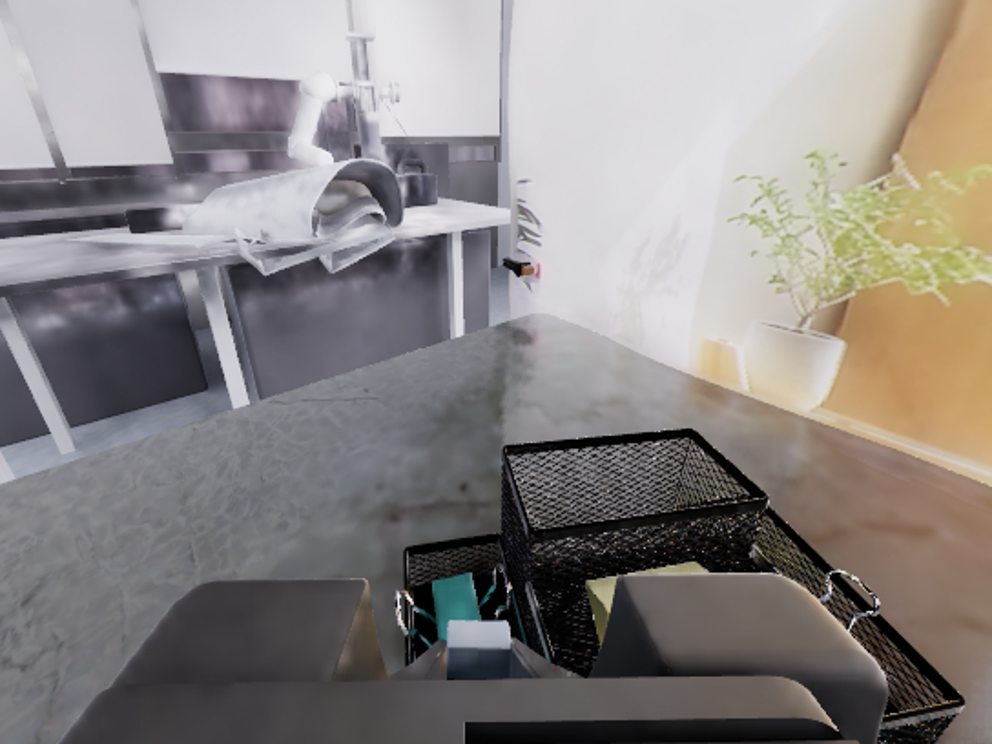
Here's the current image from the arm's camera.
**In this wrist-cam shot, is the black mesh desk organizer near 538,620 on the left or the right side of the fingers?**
right

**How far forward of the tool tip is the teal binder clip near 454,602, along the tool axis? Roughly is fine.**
0.06 metres

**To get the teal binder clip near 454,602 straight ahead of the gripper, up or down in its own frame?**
down

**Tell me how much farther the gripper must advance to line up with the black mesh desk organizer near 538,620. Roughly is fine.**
0.02 metres

